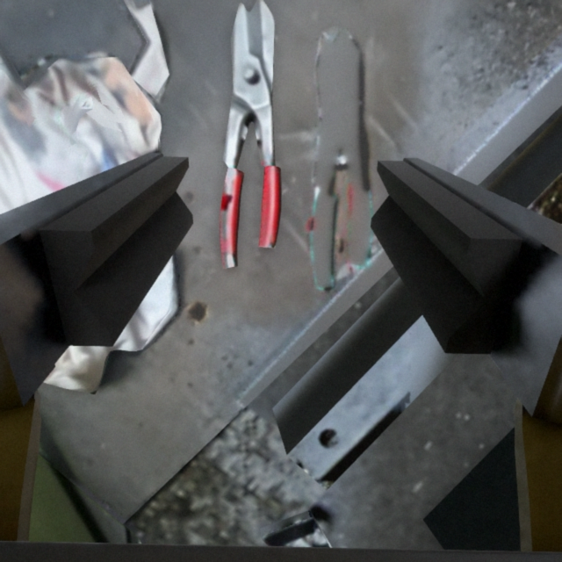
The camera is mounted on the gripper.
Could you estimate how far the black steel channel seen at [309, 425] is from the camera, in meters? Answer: 0.298 meters
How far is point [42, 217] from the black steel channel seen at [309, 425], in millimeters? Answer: 267 millimeters
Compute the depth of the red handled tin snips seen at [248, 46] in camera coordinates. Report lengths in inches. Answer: 12.5 inches
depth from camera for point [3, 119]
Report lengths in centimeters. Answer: 27.2 centimeters
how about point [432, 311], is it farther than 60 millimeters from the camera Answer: yes
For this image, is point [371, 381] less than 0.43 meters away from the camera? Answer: yes
